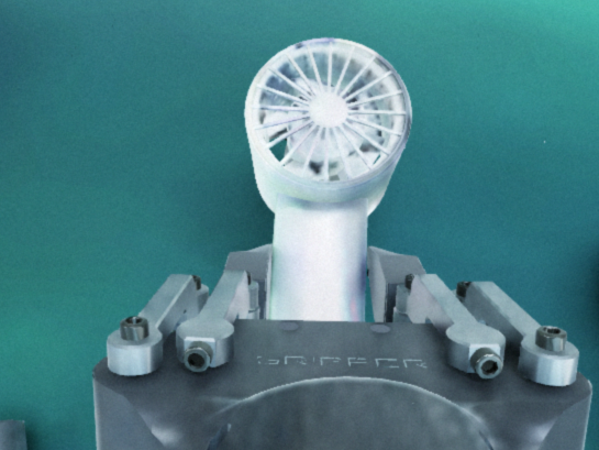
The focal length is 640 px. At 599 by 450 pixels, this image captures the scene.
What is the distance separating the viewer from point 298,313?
210 mm

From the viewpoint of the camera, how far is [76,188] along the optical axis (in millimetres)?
301

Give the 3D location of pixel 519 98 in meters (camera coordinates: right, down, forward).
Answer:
(0.110, -0.063, 0.325)

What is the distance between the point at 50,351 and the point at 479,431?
0.218m

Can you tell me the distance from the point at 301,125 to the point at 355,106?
2.0 cm

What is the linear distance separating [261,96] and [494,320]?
0.387ft

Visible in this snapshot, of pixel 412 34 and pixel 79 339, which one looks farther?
pixel 412 34

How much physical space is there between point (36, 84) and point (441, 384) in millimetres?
281

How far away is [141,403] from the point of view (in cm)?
11.0

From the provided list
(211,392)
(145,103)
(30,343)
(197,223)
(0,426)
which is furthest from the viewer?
(145,103)

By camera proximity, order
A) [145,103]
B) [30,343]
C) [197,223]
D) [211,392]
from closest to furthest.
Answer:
[211,392], [30,343], [197,223], [145,103]

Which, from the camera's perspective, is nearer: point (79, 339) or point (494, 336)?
point (494, 336)

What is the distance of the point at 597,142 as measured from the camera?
314 millimetres

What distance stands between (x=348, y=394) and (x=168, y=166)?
0.234m

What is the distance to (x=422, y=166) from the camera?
30.8 cm

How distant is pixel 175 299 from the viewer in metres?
0.138

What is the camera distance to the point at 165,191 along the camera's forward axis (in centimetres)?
30.1

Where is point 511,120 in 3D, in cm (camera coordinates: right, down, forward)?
(10.4, -5.1, 31.9)

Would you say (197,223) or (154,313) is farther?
(197,223)

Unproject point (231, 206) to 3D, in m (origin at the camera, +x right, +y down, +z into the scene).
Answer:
(-0.032, -0.009, 0.298)

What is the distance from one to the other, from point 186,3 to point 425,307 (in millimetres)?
260

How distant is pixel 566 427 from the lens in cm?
11.3

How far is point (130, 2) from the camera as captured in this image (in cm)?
34.9
